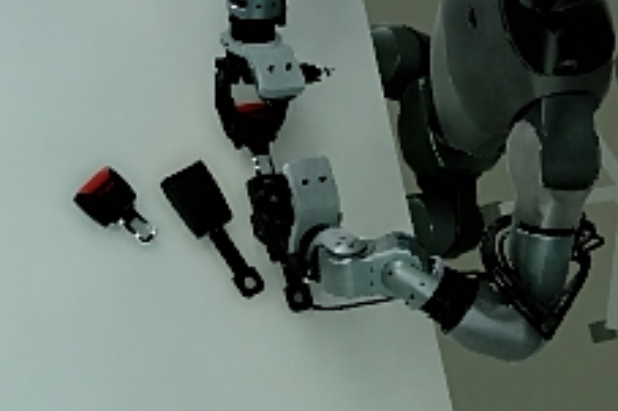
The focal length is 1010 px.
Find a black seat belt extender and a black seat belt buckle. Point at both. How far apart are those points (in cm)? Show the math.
Black seat belt extender: pixel (107, 200), depth: about 105.7 cm
Black seat belt buckle: pixel (191, 202), depth: about 109.5 cm
Difference across the image: about 7.9 cm
Depth difference = 109.5 - 105.7 = 3.8 cm
Distance = sqrt(difference across the image^2 + depth difference^2) = sqrt(7.9^2 + 3.8^2) = 8.8 cm
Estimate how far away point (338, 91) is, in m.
1.23
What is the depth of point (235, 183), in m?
1.15
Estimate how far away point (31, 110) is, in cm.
107.0
